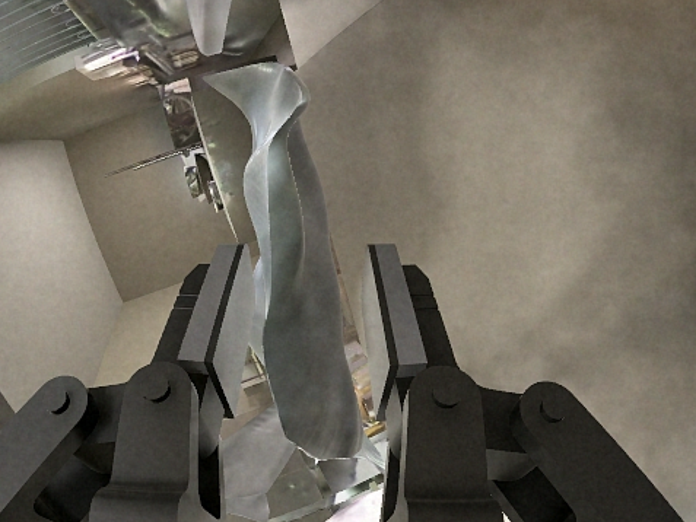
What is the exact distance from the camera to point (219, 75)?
13.7cm

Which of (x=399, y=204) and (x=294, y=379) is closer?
(x=294, y=379)

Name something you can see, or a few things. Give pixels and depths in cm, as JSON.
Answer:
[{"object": "crumpled plastic bag", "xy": [291, 251], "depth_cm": 7.7}]

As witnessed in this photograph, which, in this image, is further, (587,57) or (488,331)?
(488,331)

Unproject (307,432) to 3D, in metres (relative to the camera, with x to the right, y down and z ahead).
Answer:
(-0.010, 0.046, 0.091)

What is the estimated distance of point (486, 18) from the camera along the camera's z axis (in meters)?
0.101

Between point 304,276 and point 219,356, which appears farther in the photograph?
point 304,276

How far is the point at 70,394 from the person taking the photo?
1.84 inches

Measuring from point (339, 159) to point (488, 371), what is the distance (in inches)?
7.40

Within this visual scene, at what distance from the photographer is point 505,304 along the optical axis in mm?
157

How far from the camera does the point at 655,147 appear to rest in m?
0.070

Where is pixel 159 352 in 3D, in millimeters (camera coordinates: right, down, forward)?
(-36, 18, 63)

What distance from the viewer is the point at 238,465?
0.262 meters

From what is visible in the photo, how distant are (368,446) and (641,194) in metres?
0.293

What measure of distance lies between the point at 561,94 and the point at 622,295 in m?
0.066

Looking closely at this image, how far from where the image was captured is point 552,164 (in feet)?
0.349

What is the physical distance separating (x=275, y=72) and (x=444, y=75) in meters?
0.070

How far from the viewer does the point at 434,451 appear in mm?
47
